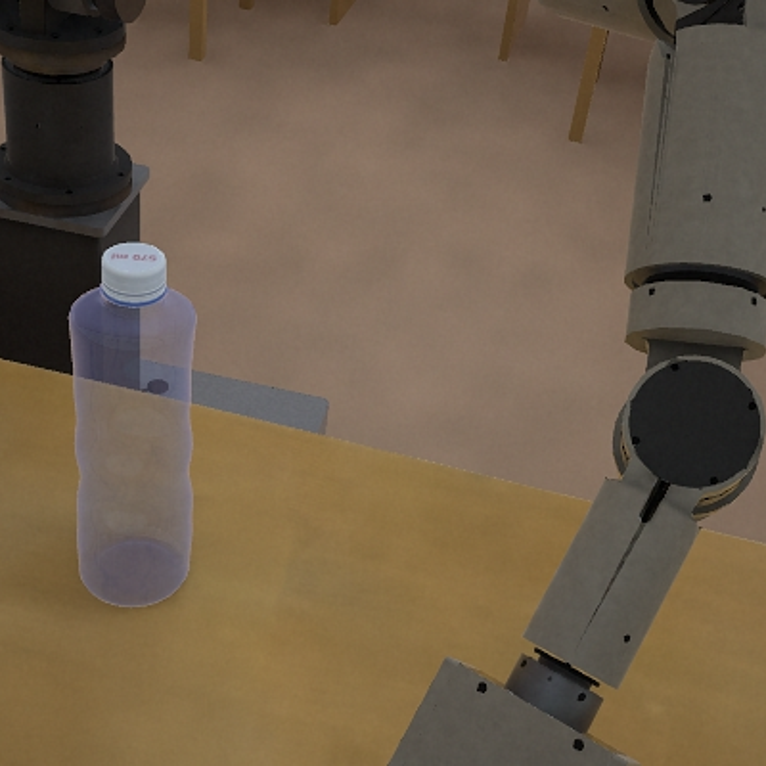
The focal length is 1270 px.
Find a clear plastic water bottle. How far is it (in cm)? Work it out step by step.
Location: (133, 518)
Endpoints: (75, 444), (193, 446)
Size in pixels = √((193 - 75)² + (446 - 444)²) = 118 px
True size ≈ 6.6 cm
Depth = focal length · true size / size in pixels = 1270 · 6.6 / 118 = 71.0 cm
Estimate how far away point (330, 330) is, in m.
2.357
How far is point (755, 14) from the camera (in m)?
0.581
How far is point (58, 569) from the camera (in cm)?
80.3
